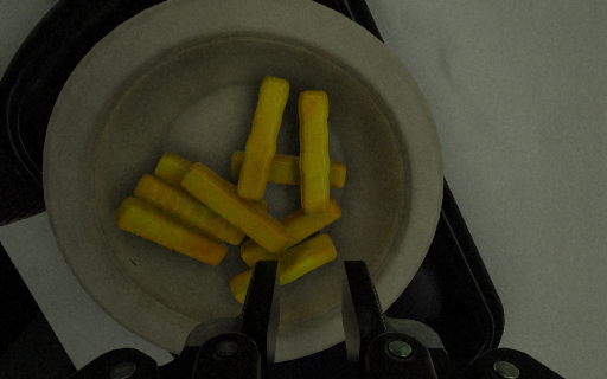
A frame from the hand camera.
which way to nudge the arm for the yellow toy fry at pixel (179, 233), left or right
Tell me briefly. Left, judging by the image.
How far forward of the tool tip is the yellow toy fry at pixel (179, 233), along the tool axis? [m] Tell me briefly. Estimated 0.054 meters.
am I lined up on the point at (168, 179) to within 0.04 meters
True or false? false
Need to align with the point at (152, 88): what's my horizontal and vertical correction? [m] Tell me briefly. Correction is 0.064 meters to the left and 0.057 meters up.
my fingertips and the point at (477, 254): how far apart? [m] Tell me briefly. That's about 0.107 meters.
